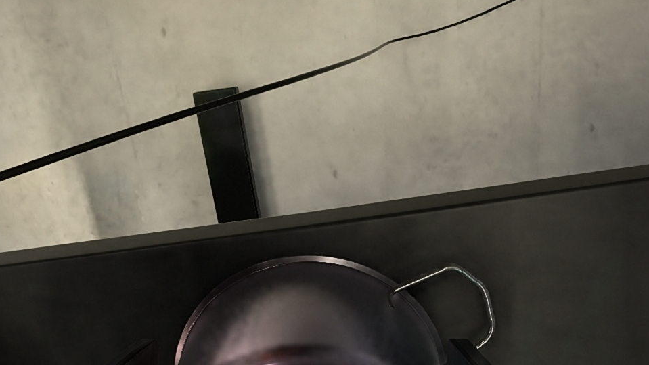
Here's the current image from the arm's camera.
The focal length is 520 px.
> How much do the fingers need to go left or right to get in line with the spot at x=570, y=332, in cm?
9.1 centimetres right
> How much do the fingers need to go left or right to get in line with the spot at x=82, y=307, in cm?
7.7 centimetres left
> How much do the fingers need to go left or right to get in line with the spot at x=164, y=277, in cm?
4.8 centimetres left
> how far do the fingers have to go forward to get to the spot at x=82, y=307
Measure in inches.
around 0.4 inches
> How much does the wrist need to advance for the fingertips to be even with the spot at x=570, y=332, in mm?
around 12 millimetres
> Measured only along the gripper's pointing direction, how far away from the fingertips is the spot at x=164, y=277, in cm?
around 0.7 centimetres
